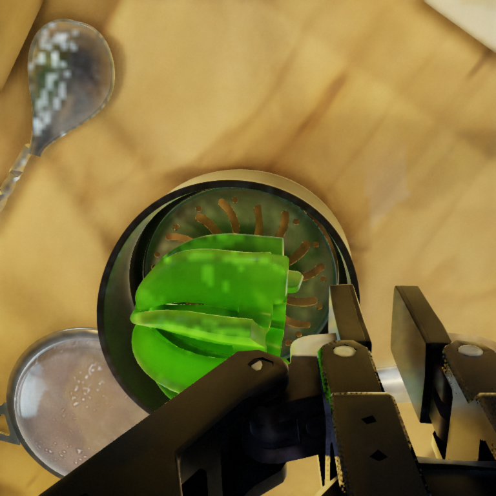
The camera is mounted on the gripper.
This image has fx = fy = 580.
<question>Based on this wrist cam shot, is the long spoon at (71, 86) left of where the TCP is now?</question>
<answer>yes</answer>
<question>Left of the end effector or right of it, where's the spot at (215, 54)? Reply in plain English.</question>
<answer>To line up with the spot at (215, 54), the gripper must shift left.</answer>
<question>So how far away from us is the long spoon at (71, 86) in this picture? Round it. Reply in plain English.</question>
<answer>Along the camera's viewing axis, the long spoon at (71, 86) is 19 cm out.</answer>
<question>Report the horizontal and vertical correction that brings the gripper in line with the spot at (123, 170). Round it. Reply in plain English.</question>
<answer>Relative to where the gripper currently aims, the spot at (123, 170) lies 8 cm to the left and 3 cm up.</answer>
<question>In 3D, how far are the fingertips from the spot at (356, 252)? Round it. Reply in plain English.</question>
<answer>Right now, the spot at (356, 252) is 4 cm from the gripper tips.</answer>
